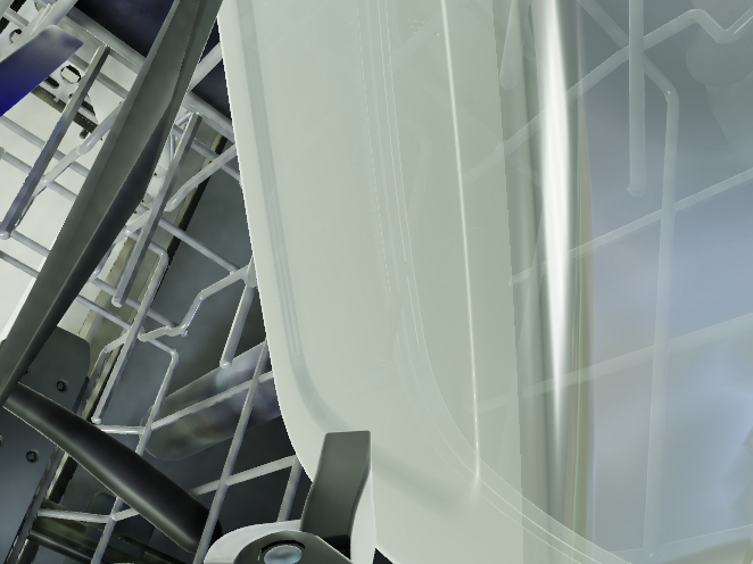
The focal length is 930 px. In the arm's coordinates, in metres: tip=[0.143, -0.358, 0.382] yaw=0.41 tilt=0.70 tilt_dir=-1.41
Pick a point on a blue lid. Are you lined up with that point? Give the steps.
Blue lid: at (10, 83)
Going straight down, the gripper lands: above the picture
Gap right in the picture ≈ -0.145 m
Gap up in the picture ≈ 0.007 m (measured parallel to the ground, though from here the point appears below the landing spot)
Picture right, in the arm's axes = (cos(yaw), sin(yaw)) = (cos(0.41), sin(0.41)) = (0.917, 0.399)
Picture up, in the arm's axes = (-sin(yaw), cos(yaw)) = (-0.399, 0.917)
Move = gap right · picture right + gap up · picture up = -0.145 · (0.917, 0.399) + 0.007 · (-0.399, 0.917) = (-0.136, -0.051) m
Target = tip + move = (0.143, -0.358) + (-0.136, -0.051) = (0.007, -0.409) m
Distance to move = √((-0.136)² + (-0.051)²) = 0.145 m
Lined up (within 0.02 m)? 0.145 ≥ 0.02, so no
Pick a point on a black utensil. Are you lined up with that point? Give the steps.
Black utensil: at (110, 455)
Going straight down, the gripper lands: above the picture
Gap right in the picture ≈ -0.195 m
Gap up in the picture ≈ -0.212 m
Picture right, in the arm's axes = (cos(yaw), sin(yaw)) = (cos(0.41), sin(0.41)) = (0.917, 0.399)
Picture up, in the arm's axes = (-sin(yaw), cos(yaw)) = (-0.399, 0.917)
Move = gap right · picture right + gap up · picture up = -0.195 · (0.917, 0.399) + (-0.212) · (-0.399, 0.917) = (-0.094, -0.272) m
Target = tip + move = (0.143, -0.358) + (-0.094, -0.272) = (0.049, -0.630) m
Distance to move = √((-0.094)² + (-0.272)²) = 0.288 m
Lined up (within 0.02 m)? 0.288 ≥ 0.02, so no
